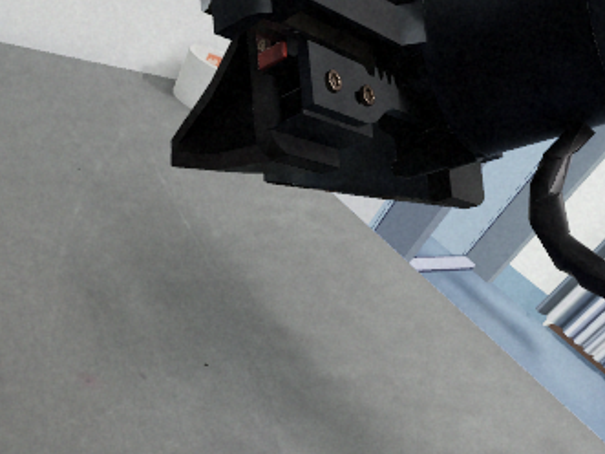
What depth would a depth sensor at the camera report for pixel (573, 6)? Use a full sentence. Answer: The camera is separated from pixel (573, 6) by 13.8 cm.
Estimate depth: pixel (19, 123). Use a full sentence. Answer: From where the picture was taken, pixel (19, 123) is about 50.4 cm away.
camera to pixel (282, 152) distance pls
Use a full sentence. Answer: The estimated depth of pixel (282, 152) from the camera is 14.3 cm.
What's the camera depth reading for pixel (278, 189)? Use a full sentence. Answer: The distance between the camera and pixel (278, 189) comes out to 68.4 cm.
